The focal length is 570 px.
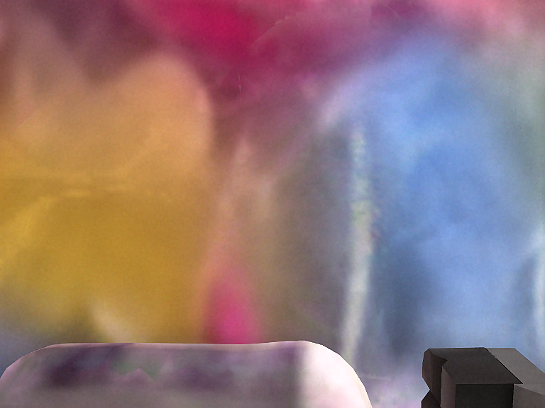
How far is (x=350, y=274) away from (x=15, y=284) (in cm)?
7.1

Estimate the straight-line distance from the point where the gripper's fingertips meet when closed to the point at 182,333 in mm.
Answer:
21

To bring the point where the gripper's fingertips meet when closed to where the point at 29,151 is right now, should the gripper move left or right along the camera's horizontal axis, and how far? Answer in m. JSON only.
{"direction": "left", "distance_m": 0.043}

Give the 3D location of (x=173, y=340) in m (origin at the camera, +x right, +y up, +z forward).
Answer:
(-0.021, -0.029, 0.119)

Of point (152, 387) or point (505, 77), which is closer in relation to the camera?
point (152, 387)

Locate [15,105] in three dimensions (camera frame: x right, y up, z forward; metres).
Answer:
(-0.061, 0.023, 0.134)

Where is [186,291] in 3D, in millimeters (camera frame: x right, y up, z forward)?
(-18, -19, 120)

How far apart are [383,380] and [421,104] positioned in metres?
0.064

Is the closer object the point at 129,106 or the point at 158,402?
the point at 158,402

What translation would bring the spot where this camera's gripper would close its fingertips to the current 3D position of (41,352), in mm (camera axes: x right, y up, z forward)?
(-26, 7, -6)

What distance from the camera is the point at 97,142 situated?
0.421 ft

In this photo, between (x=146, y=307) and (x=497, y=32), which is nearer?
(x=146, y=307)

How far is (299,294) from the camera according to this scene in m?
0.113

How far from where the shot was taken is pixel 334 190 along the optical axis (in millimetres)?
119

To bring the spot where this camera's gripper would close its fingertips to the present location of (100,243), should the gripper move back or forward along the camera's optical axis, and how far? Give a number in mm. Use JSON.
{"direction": "forward", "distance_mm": 24}

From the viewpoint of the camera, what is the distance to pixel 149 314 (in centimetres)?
12.2

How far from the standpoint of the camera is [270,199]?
0.413 feet

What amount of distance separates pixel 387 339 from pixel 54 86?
9.5 cm

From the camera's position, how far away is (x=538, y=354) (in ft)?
0.396

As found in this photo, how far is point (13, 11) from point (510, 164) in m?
0.123

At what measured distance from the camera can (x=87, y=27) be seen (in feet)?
0.441

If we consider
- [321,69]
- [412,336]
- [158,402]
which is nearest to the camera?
[158,402]

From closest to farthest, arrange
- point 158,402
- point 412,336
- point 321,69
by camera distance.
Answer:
point 158,402, point 412,336, point 321,69

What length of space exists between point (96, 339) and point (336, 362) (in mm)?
57

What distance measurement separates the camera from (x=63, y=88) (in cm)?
13.4

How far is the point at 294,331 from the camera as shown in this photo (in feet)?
0.373

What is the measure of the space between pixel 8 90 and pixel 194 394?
0.293 ft
